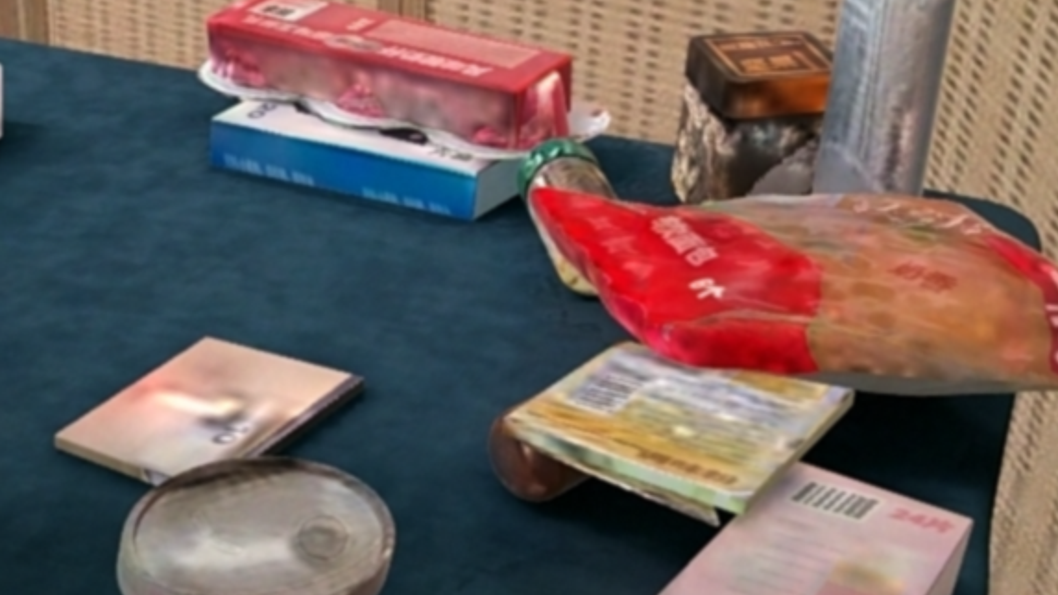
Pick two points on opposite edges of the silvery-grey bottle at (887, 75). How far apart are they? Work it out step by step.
Real size ≈ 5.0 cm
Edges: (830, 66), (941, 84)
Apparent size = √((941 − 830)² + (84 − 66)²) = 112 px
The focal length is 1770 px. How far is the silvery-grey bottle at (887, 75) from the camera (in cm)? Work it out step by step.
Distance = focal length × real size ÷ apparent size = 1770 × 5.0 ÷ 112 = 79.0 cm
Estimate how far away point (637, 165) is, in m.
0.940
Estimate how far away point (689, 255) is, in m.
0.705
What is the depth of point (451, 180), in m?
0.872
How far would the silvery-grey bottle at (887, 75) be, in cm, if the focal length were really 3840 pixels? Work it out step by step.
Distance = focal length × real size ÷ apparent size = 3840 × 5.0 ÷ 112 = 171.4 cm
